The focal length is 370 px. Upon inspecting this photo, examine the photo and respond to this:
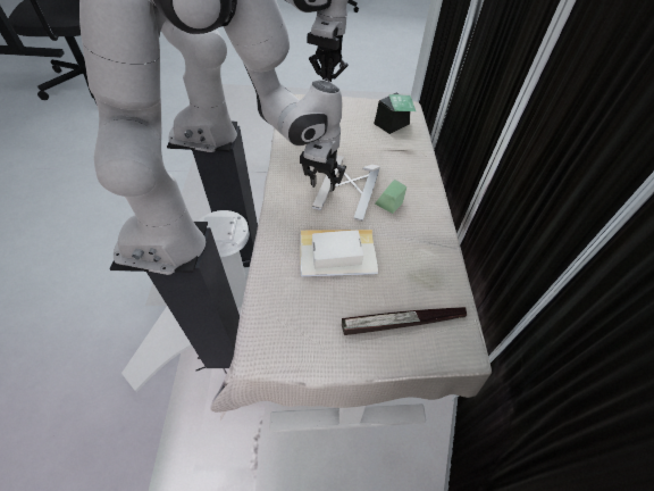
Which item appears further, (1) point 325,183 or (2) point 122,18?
(1) point 325,183

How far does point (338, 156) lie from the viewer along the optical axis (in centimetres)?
129.6

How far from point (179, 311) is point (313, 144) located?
66.2 cm

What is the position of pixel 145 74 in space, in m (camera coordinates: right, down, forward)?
(-0.302, -0.287, 0.658)

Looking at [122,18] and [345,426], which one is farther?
[345,426]

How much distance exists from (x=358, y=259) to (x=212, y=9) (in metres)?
0.626

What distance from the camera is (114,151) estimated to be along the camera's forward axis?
70.1 cm

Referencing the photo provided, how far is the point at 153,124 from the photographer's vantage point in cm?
79.0

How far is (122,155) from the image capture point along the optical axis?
0.700 meters

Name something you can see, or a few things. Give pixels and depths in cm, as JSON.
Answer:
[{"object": "dark red folded fan", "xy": [432, 316], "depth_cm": 91.2}, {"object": "white cardboard box", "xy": [334, 255], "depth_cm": 98.4}, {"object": "green block", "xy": [395, 199], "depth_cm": 110.2}]

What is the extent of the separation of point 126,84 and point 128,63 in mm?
38

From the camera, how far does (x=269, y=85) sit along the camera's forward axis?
0.919m

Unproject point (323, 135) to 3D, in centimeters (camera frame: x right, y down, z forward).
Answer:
(-0.9, -27.9, 95.6)

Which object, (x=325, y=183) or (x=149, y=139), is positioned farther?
(x=325, y=183)

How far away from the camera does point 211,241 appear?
3.670 feet

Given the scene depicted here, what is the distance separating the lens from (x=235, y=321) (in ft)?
4.741

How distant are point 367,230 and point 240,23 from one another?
602 millimetres

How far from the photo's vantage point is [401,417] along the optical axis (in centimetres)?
142.7
